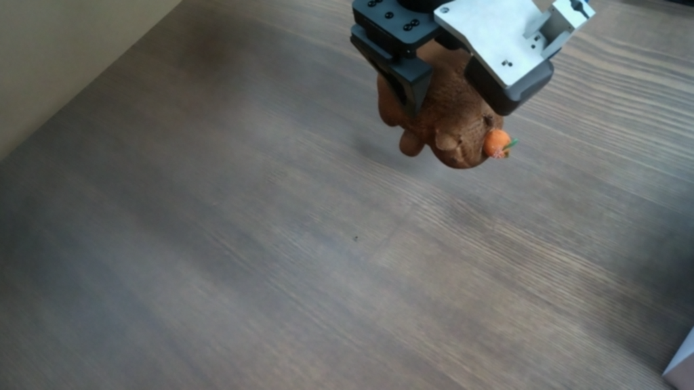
What's the z-distance of the spot at pixel x=678, y=59 from the camera, in inches?
21.5
How much distance separates the camera from the spot at pixel x=476, y=310, in inches?
17.4
what depth is the spot at pixel x=371, y=99 at
Report lengths in inches.
23.5
Is the spot at pixel x=539, y=198 nearer the camera than the spot at pixel x=690, y=1, or is it the reverse?
spot at pixel x=539, y=198
Need depth of the spot at pixel x=152, y=132 from the camera. Report lengths in inches.
24.9
What depth would a depth sensor at the camera report for the spot at pixel x=4, y=11, in inches?
23.1
